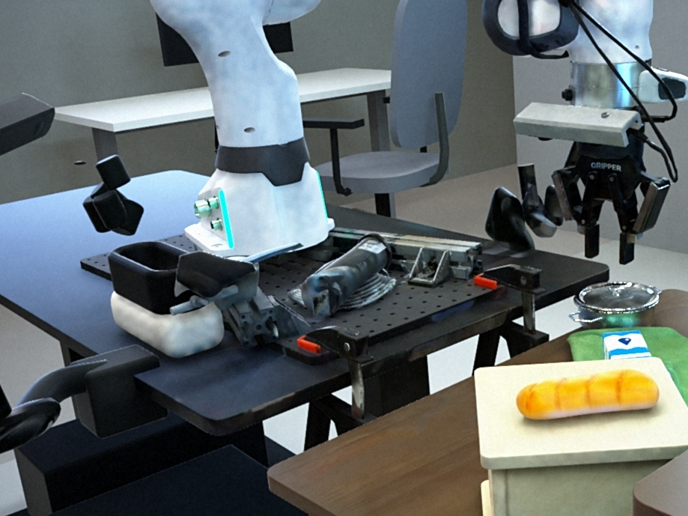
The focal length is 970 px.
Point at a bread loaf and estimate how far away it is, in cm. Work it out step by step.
Pixel: (558, 401)
Edge pixels: (515, 401), (658, 385)
Span in pixels = sqrt((658 - 515)^2 + (401 - 385)^2) = 144 px
Real span: about 10.0 cm
Distance from the camera = focal length * real span / span in pixels = 970 * 10.0 / 144 = 67.4 cm
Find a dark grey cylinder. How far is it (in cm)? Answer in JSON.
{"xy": [332, 284], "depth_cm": 111.5}
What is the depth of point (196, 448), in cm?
187.7
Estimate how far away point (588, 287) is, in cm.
117.3
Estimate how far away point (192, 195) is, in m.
1.872
